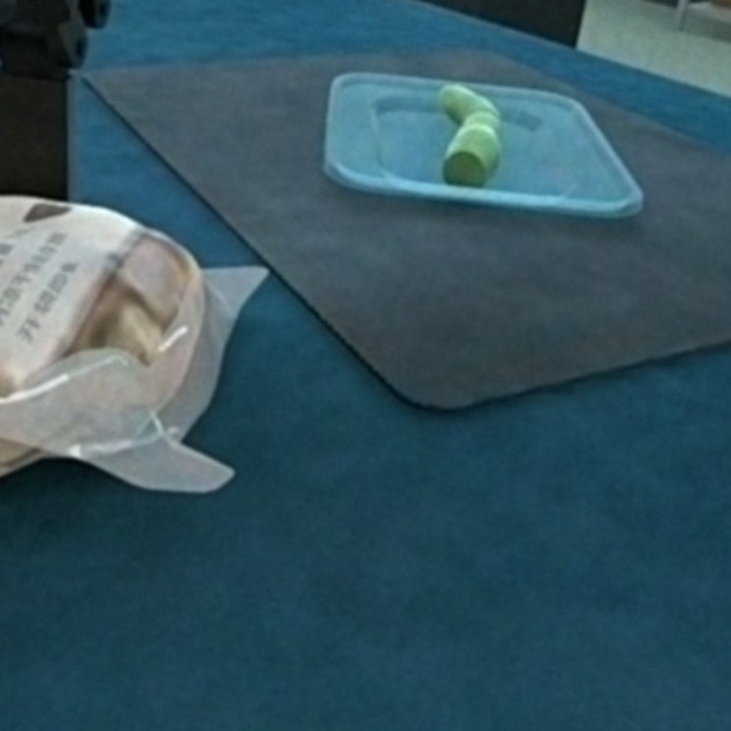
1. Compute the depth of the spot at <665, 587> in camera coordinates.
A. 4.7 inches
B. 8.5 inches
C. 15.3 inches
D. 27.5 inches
B. 8.5 inches
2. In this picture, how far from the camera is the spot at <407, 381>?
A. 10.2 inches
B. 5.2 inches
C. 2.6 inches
A. 10.2 inches
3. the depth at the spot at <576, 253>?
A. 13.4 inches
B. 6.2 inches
A. 13.4 inches
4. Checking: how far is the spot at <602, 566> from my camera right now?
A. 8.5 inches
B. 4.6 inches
A. 8.5 inches
